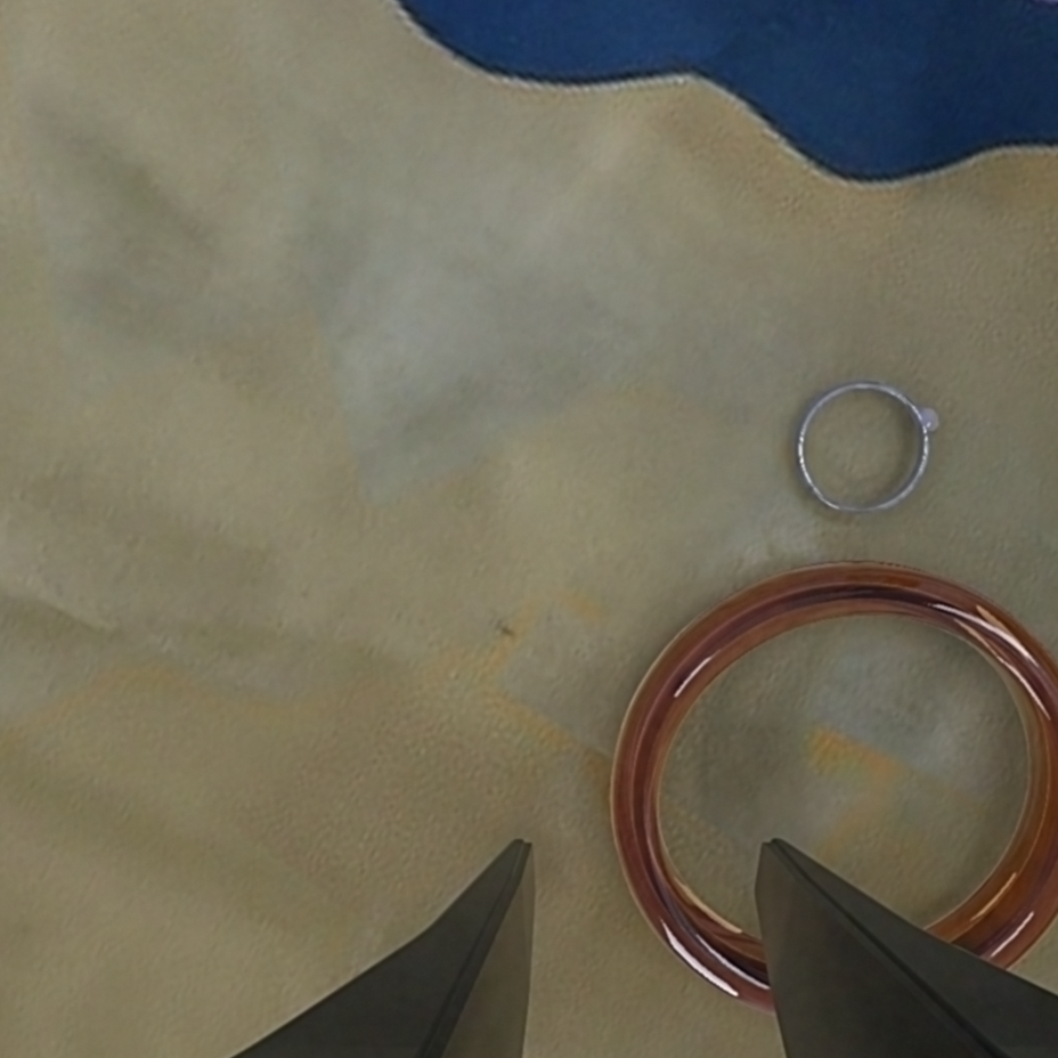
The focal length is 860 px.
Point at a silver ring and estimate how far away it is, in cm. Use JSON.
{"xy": [921, 416], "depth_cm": 13.3}
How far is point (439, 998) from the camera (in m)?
0.06
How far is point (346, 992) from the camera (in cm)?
6.4
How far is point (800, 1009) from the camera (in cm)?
9.5
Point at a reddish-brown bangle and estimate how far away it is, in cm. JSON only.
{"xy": [767, 611], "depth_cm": 12.6}
